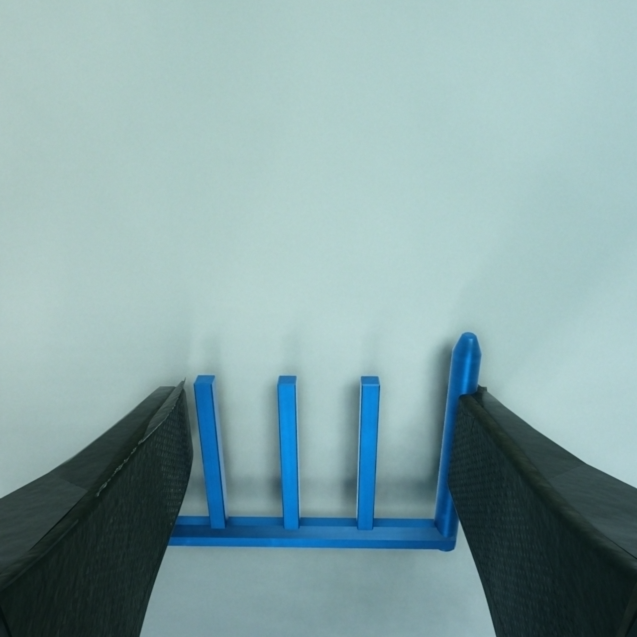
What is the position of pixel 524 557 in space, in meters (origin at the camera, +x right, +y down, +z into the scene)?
(0.032, 0.037, 0.080)

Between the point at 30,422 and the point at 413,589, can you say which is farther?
the point at 413,589

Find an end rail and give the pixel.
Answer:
(363, 529)

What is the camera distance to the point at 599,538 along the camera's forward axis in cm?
6.2

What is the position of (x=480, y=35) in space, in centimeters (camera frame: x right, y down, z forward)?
(2.9, -5.0, 9.3)

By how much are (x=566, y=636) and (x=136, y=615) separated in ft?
0.228

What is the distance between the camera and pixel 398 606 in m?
0.156

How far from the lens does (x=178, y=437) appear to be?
114mm

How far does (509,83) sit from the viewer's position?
0.097 metres

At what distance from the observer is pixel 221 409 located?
0.419ft

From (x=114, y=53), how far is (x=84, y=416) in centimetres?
8.3

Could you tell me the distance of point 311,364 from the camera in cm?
12.2

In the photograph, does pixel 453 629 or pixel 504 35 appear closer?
pixel 504 35

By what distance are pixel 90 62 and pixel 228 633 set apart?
16.0 cm

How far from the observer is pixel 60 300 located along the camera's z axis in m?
0.117

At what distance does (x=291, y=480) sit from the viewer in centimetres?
12.2

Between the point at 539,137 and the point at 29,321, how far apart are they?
115 mm

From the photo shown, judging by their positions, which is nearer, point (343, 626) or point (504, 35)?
point (504, 35)
